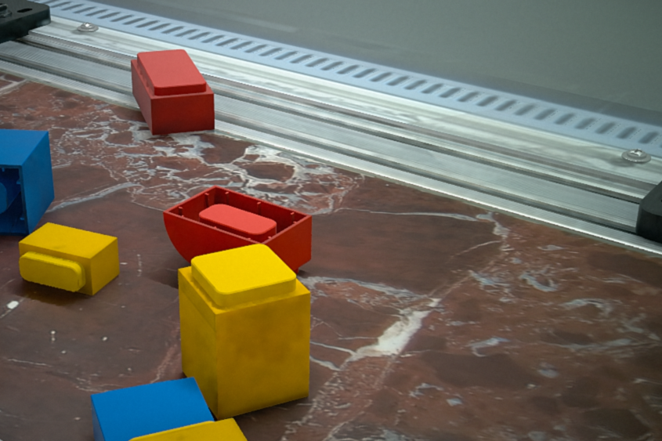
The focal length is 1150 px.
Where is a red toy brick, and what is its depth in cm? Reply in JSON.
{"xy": [154, 74], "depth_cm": 58.1}
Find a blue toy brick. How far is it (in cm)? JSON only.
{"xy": [6, 200], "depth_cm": 46.9}
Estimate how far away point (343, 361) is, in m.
0.391
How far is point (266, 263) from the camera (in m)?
0.361
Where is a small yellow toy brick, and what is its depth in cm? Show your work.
Location: (56, 267)
Endpoints: (18, 247), (119, 269)
Apparent size = √((119 - 18)² + (269 - 247)²) = 103 px
Physical size ≈ 3.8 cm
Depth = focal length × physical size / apparent size = 1150 × 3.8 / 103 = 42.4 cm
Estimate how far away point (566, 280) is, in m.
0.442
